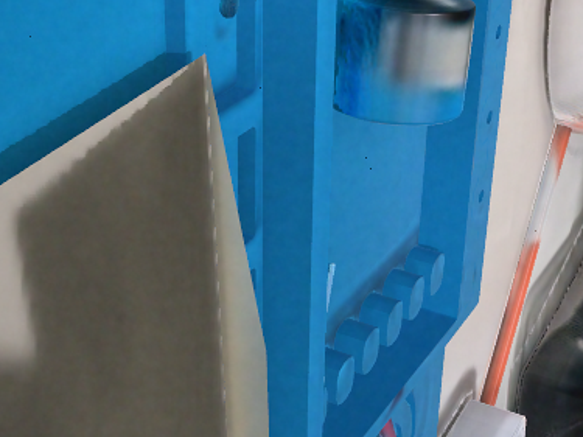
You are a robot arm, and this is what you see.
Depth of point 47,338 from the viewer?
Somewhere near 4.2 inches.

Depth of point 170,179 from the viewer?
Somewhere near 4.7 inches.

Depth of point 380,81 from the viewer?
Somewhere near 5.5 inches.

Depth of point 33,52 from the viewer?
Somewhere near 4.0 inches.

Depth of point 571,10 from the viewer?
Somewhere near 9.6 inches.

